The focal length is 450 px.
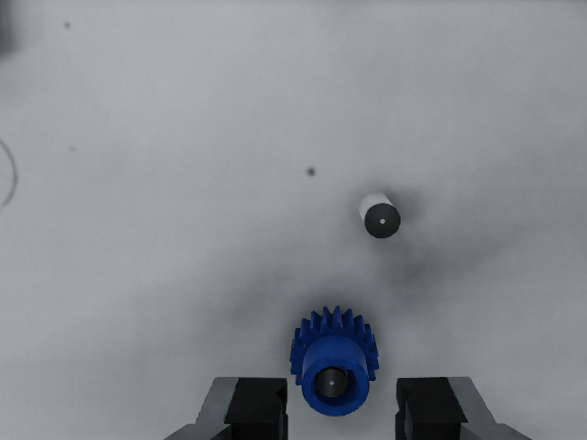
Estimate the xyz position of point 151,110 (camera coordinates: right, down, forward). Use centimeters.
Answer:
(-3.4, -2.6, 11.2)

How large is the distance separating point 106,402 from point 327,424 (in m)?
0.062

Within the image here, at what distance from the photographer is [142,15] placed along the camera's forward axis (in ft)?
0.354

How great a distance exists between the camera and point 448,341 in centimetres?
12.0

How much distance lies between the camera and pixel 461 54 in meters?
0.105

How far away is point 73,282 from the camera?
123 millimetres

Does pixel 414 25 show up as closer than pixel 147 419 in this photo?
Yes

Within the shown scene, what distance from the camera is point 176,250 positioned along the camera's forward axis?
0.392 ft

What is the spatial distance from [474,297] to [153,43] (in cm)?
10.2

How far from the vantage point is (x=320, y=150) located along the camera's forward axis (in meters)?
0.112

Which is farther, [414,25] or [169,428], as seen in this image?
[169,428]

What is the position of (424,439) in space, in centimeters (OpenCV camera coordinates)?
(2.3, 3.8, 7.7)

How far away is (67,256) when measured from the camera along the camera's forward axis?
122 mm

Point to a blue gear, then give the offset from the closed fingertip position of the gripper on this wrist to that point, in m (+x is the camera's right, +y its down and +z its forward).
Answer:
(314, 345), offset (-0.005, -0.009, 0.011)

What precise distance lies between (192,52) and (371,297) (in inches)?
2.96

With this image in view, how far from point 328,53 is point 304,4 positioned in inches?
0.48

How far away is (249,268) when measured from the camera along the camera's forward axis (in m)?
0.119

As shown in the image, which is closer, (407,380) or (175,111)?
(407,380)
